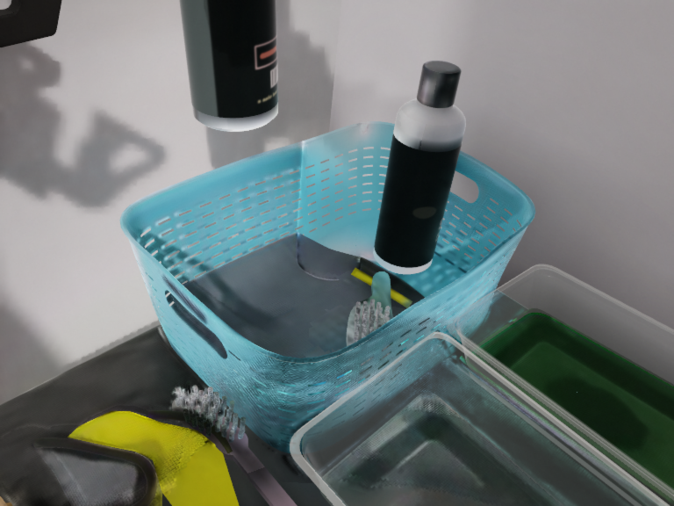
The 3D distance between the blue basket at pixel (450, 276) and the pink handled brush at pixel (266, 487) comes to 24.2 cm.
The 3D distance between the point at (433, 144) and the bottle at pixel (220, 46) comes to 16.9 cm.
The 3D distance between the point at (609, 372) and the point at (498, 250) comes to 12.0 cm.
